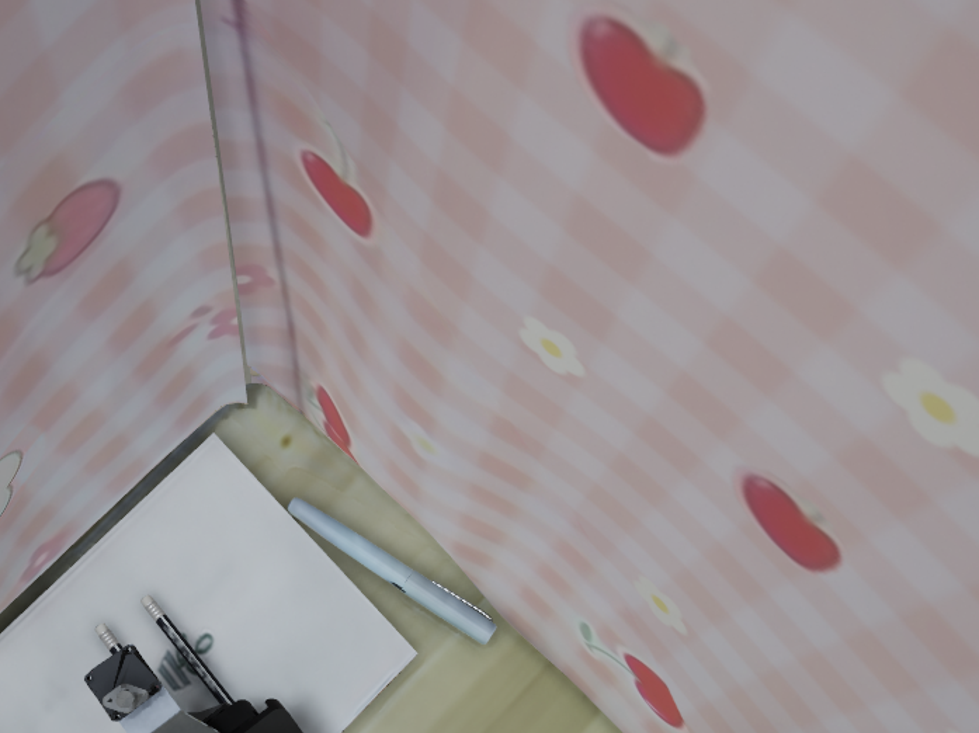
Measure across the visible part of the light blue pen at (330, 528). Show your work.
Physical span ~ 8.3 cm
Endpoints: (289, 501), (406, 579)
Span in the image = sqrt((406 - 289)**2 + (579 - 501)**2) = 141 px
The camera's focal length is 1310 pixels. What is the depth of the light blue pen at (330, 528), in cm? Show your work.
Depth = focal length * physical span / span in the image = 1310 * 8.3 / 141 = 77.1 cm
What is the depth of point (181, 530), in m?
0.762
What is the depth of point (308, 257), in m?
0.595
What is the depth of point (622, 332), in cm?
41.7
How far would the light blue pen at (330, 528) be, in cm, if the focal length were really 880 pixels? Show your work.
Depth = focal length * physical span / span in the image = 880 * 8.3 / 141 = 51.8 cm
